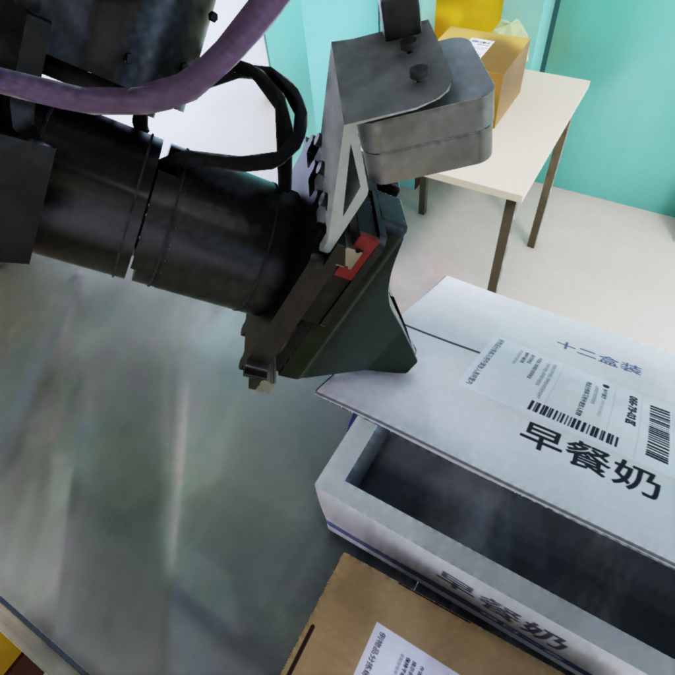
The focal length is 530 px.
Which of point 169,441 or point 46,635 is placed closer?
point 46,635

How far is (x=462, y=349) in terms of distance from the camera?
1.113 ft

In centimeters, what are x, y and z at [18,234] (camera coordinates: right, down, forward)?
(-9.1, -3.0, 15.1)

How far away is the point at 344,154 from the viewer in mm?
159

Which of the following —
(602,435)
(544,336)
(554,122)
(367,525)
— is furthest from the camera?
(554,122)

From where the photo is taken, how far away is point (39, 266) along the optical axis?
629 mm

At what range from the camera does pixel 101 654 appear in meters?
0.375

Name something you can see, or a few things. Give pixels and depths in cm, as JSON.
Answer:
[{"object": "table", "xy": [510, 215], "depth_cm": 156.0}]

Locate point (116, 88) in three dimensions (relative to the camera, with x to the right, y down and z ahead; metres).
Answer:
(-0.049, -0.055, 0.116)

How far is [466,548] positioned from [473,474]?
0.121m

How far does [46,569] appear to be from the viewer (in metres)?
0.414

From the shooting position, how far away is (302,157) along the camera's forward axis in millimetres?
233

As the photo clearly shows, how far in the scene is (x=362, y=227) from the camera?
0.616 ft

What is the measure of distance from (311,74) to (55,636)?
1.869m

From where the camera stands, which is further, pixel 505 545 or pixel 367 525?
pixel 505 545

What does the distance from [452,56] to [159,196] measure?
0.109 metres

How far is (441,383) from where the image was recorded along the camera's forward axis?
303mm

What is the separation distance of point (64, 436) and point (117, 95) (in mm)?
445
